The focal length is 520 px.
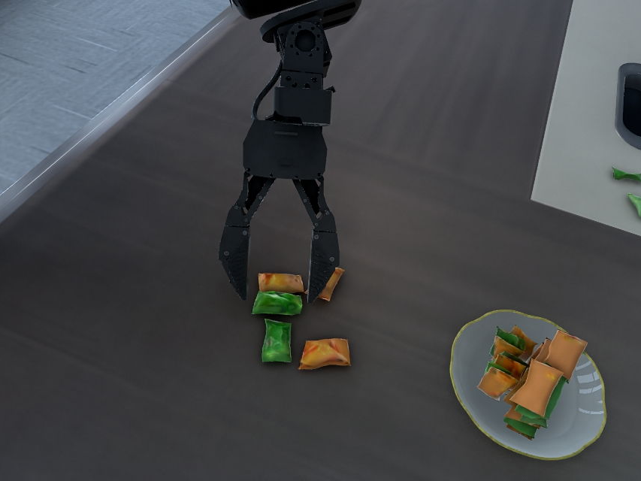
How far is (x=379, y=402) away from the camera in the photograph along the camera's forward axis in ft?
1.69

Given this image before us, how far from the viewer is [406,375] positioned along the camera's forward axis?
1.758 ft

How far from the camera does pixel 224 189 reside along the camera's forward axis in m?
0.69

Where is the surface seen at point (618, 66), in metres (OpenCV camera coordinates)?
(0.559, -0.326, 0.965)

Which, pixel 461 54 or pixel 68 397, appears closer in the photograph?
pixel 68 397

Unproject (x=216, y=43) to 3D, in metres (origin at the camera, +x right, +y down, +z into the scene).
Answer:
(-0.180, -0.340, 0.908)

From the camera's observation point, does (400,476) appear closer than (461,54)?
Yes

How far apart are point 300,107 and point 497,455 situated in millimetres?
367

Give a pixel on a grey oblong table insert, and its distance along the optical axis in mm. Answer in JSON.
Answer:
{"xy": [636, 82], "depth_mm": 966}

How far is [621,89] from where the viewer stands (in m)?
0.91

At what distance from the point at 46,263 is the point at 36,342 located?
100 millimetres

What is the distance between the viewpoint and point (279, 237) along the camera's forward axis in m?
0.64

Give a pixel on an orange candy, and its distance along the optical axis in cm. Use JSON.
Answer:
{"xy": [272, 283], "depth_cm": 58.4}

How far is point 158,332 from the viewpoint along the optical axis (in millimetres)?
548

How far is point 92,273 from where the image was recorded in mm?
588

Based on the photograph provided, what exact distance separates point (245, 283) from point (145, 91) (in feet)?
1.42

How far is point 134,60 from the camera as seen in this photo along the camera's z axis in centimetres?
215.5

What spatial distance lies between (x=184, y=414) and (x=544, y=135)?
2.169 ft

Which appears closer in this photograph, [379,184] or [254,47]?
[379,184]
